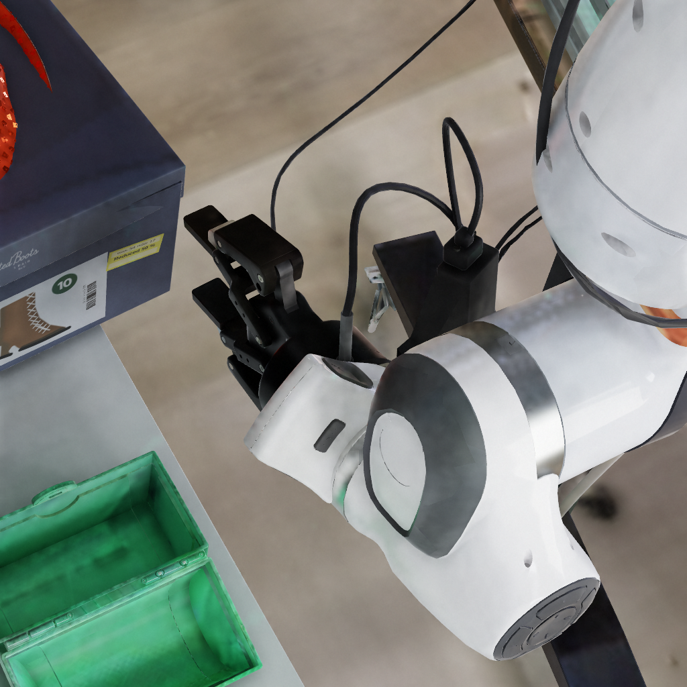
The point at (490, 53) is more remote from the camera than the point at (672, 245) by 60.2 in.
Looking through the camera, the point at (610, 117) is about 27.5 in away.
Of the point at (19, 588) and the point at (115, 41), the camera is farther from the point at (115, 41).
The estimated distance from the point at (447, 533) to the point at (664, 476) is 41.5 in.
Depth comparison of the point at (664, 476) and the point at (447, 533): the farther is the point at (664, 476).
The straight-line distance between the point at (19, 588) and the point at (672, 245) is 23.3 in.
